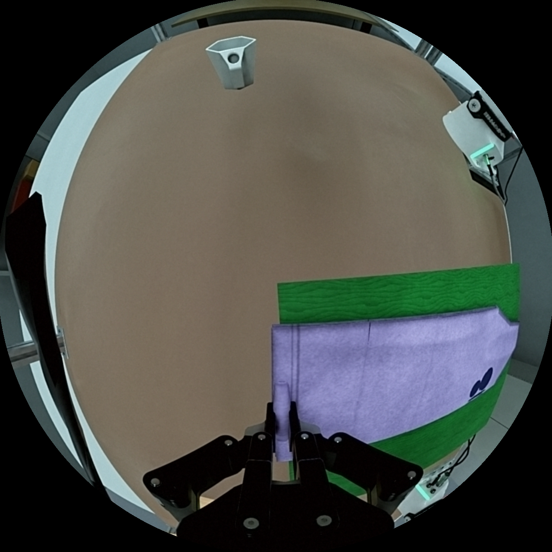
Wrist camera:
Operator: Report the depth value at the folded purple cloth at 340,394. Give it in cm. Digits only.
Robot: 13.2
Operator: Guess how far the grey cup at 231,70 is from the lens. Give it in cm. Digits only.
Robot: 17.2
Operator: Compute the depth of pixel 366,281 in camera coordinates. Give it in cm. Digits only.
Robot: 14.3
Operator: How far off is pixel 385,381 from whoever took this picture, in cm? Digits only.
Robot: 13.3
Operator: what depth is pixel 440,388 at
Give it in cm. Digits only.
Robot: 13.2
Operator: How far away does pixel 419,398 sit from the point where this was shot, in cm? Digits only.
Robot: 13.3
Operator: Q: distance between the folded purple cloth at 340,394 and pixel 440,388, in cm? Digits only.
Robot: 13.5
Operator: What's the distance between the grey cup at 231,70 and pixel 411,308, in cm? Digits only.
Robot: 40.5
